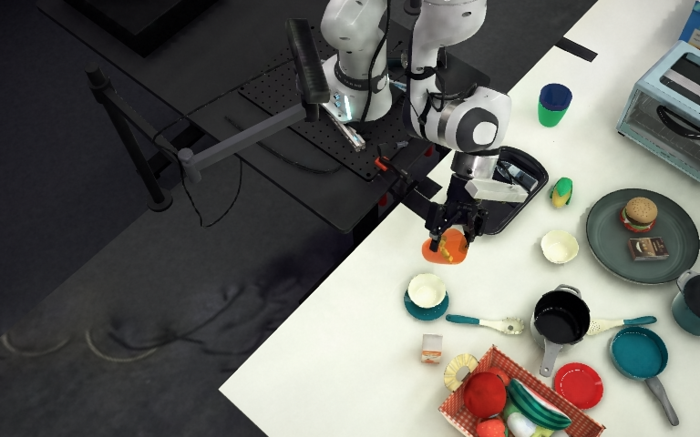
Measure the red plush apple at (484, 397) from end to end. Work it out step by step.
Real size ≈ 8.8 cm
Endpoints: (484, 371), (484, 417)
Size in pixels = 417 - 371 = 46 px
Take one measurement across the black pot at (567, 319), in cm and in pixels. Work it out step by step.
Real size ≈ 11.3 cm
Endpoints: (534, 310), (575, 345)
Size in pixels = √((575 - 534)² + (345 - 310)²) = 54 px
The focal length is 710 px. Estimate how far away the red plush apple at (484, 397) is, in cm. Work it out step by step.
Distance from the camera = focal length · real size / size in pixels = 710 · 8.8 / 46 = 135.8 cm
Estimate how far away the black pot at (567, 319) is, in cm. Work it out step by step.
Distance from the camera = focal length · real size / size in pixels = 710 · 11.3 / 54 = 148.6 cm
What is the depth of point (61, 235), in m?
2.637
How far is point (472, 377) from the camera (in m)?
1.402
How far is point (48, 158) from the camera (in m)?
2.822
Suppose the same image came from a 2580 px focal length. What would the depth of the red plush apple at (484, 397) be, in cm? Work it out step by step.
Distance from the camera = focal length · real size / size in pixels = 2580 · 8.8 / 46 = 493.6 cm
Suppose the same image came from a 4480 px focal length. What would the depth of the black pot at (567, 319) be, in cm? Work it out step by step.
Distance from the camera = focal length · real size / size in pixels = 4480 · 11.3 / 54 = 937.5 cm
